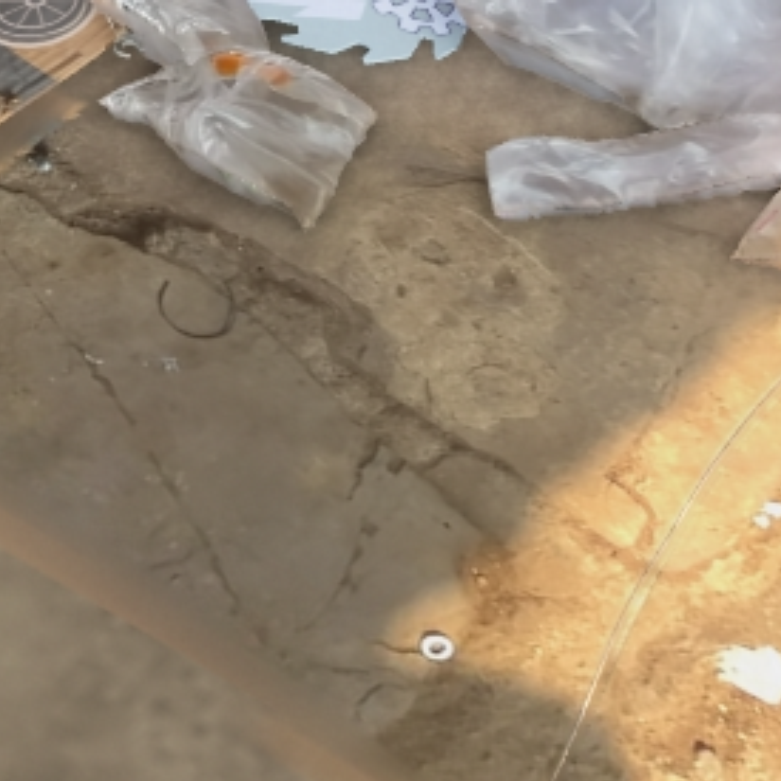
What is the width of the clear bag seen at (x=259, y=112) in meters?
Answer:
0.14 m
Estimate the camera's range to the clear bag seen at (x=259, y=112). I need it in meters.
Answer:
1.83 m
